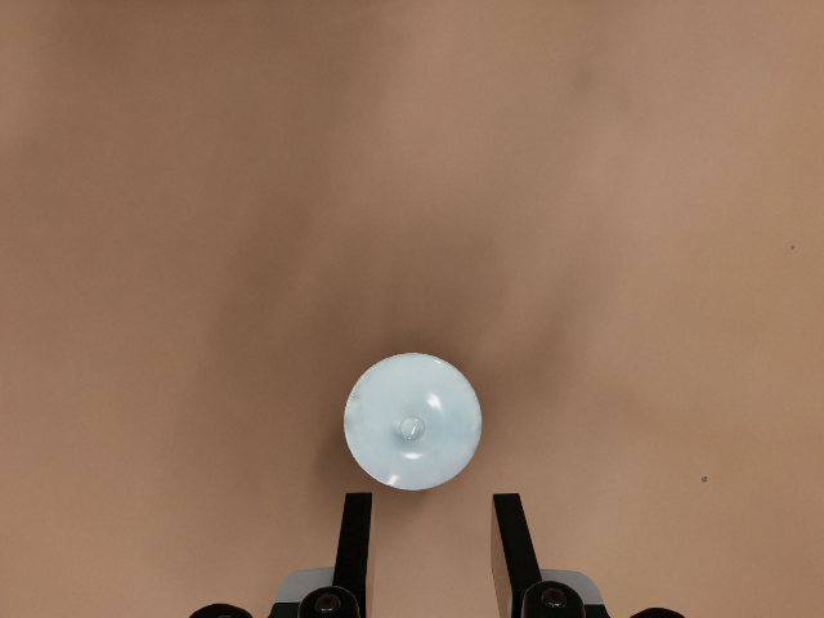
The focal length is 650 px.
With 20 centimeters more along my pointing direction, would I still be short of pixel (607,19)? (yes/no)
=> No.
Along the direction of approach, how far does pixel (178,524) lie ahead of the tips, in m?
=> 0.096 meters.
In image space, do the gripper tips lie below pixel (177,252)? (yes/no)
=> Yes.
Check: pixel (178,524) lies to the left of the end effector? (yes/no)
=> Yes.
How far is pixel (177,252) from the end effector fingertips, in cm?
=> 16.7 centimeters.
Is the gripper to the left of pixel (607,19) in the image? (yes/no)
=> Yes.
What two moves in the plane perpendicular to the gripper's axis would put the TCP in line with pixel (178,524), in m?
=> Left: 0.109 meters, then down: 0.069 meters.
